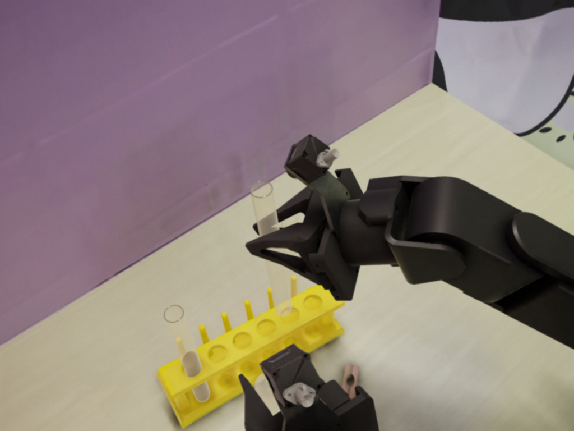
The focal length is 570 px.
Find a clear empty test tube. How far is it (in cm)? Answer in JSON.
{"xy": [258, 191], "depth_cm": 50.0}
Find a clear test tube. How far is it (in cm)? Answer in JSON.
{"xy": [179, 334], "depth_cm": 57.2}
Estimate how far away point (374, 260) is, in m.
0.470
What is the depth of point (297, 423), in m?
0.358
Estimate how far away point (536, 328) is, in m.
0.480
